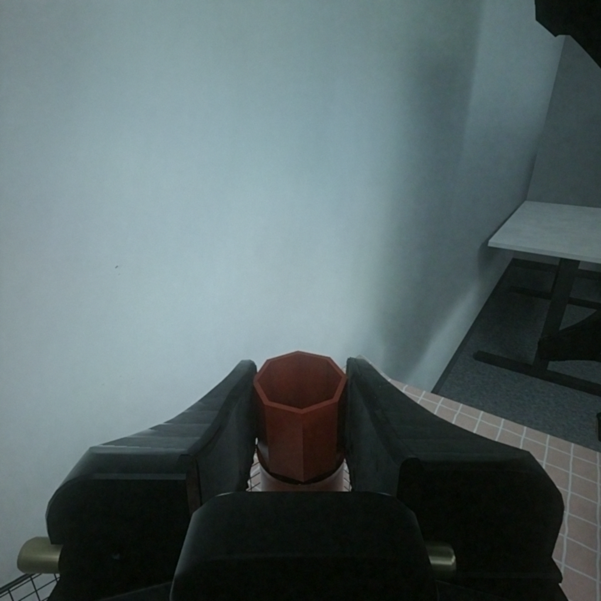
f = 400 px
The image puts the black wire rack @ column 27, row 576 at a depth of 271 mm.
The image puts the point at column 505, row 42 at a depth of 1530 mm.
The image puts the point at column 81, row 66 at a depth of 321 mm.
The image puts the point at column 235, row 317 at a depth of 559 mm.
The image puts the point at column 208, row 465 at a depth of 65 mm.
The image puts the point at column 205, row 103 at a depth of 430 mm.
